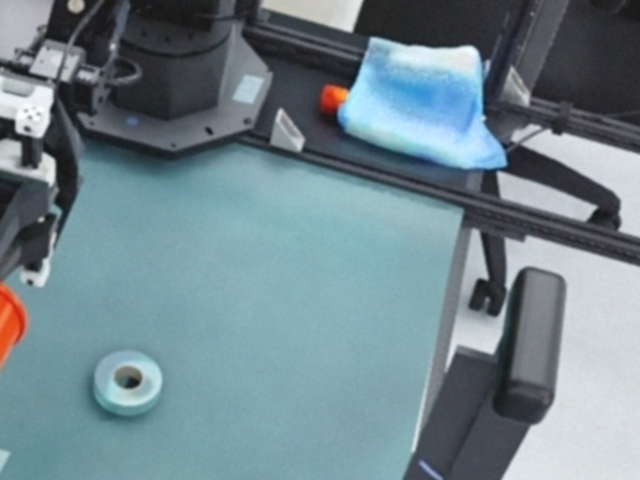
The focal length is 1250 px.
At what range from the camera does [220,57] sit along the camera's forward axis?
114.6cm

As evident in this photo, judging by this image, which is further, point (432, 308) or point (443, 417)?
point (432, 308)

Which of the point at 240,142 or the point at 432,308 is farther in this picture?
the point at 240,142

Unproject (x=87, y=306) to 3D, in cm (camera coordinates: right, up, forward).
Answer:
(-19.3, -5.5, 102.8)

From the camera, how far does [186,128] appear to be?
1159 millimetres

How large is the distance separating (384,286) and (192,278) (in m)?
0.170

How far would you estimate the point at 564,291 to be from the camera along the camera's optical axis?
68.6 centimetres

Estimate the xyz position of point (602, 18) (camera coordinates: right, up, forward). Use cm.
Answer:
(42.6, 33.5, 191.7)

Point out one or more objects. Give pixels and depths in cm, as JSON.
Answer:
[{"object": "bracket", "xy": [283, 136], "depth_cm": 116.0}, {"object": "blue cloth", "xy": [421, 101], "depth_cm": 125.9}]

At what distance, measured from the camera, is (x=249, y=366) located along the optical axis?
1.018 metres

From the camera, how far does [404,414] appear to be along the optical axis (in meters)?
1.015

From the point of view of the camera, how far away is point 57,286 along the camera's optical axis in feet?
3.401

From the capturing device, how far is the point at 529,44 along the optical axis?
1.701m

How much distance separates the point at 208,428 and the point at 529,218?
380 millimetres

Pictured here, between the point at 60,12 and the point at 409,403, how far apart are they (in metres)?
0.424

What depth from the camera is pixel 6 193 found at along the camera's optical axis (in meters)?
0.732

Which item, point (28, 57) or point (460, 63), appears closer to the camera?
point (28, 57)

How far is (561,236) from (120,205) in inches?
16.11
